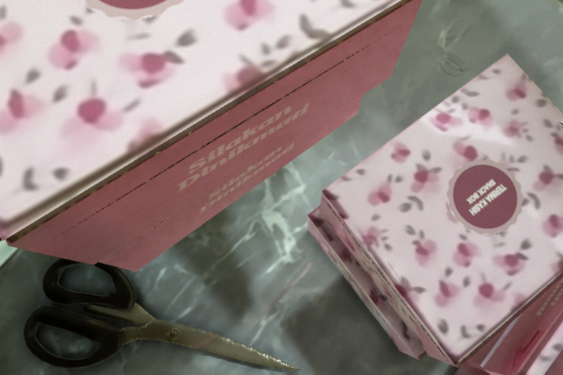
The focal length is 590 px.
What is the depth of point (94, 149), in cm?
16.4
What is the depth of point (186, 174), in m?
0.196
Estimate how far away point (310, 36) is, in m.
0.176
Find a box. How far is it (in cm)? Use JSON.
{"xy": [392, 323], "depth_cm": 37.7}
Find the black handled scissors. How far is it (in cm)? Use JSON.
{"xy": [110, 334], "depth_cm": 43.1}
